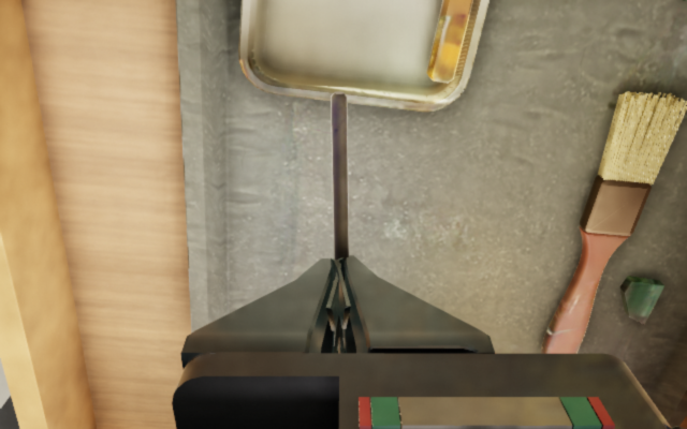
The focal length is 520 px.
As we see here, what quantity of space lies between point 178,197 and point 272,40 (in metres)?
0.09

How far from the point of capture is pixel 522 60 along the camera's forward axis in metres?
0.23

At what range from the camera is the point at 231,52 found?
0.22 m

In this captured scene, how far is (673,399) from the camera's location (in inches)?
11.99

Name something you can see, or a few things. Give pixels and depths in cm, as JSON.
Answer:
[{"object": "thin brown file", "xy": [335, 121], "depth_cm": 13.6}, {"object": "utility knife", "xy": [443, 42], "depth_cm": 21.0}, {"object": "brush", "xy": [656, 118], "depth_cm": 22.9}, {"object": "green wax offcut", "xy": [642, 299], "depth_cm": 27.8}]

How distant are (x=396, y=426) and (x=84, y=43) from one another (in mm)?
220

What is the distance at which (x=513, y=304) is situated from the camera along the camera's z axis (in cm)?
28.6

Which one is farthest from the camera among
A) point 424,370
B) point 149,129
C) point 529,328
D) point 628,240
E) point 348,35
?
point 529,328

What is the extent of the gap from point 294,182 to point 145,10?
0.10 metres

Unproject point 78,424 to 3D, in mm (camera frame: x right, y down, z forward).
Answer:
(-156, 124, 307)

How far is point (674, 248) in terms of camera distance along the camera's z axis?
269 millimetres

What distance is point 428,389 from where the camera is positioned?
2.89 inches

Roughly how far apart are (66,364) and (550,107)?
0.28 meters

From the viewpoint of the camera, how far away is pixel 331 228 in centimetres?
26.3

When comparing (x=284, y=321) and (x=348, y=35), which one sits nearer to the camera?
(x=284, y=321)

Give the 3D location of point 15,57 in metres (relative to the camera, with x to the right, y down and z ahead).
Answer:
(-0.136, -0.065, 0.215)

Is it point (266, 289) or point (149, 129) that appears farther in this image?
point (266, 289)

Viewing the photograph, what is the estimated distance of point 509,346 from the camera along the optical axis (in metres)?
0.30
